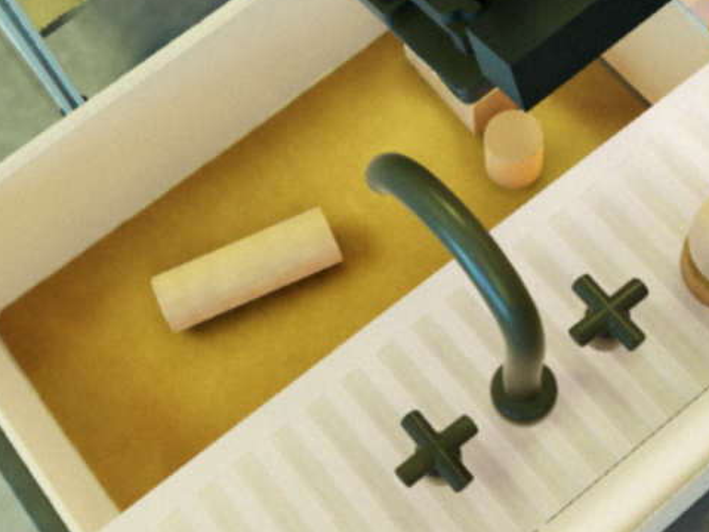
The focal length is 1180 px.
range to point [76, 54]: 47.4 inches
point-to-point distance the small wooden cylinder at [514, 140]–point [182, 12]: 27.9 inches
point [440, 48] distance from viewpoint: 18.3 inches
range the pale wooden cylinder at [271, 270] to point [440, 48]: 6.1 inches
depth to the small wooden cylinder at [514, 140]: 22.5 inches
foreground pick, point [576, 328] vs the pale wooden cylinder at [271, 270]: Point [576, 328]
